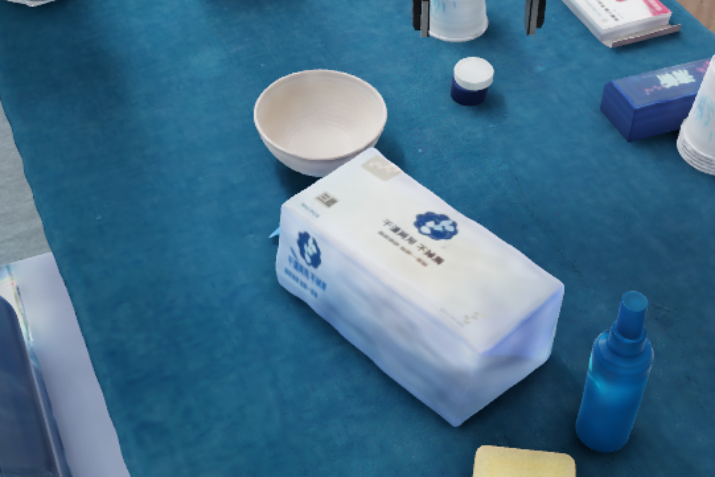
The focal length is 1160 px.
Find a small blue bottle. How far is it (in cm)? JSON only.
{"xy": [615, 385], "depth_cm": 80.0}
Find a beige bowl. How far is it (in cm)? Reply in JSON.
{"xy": [316, 126], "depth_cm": 109.1}
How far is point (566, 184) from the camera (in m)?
1.06
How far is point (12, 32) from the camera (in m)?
1.19
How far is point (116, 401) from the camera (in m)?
0.87
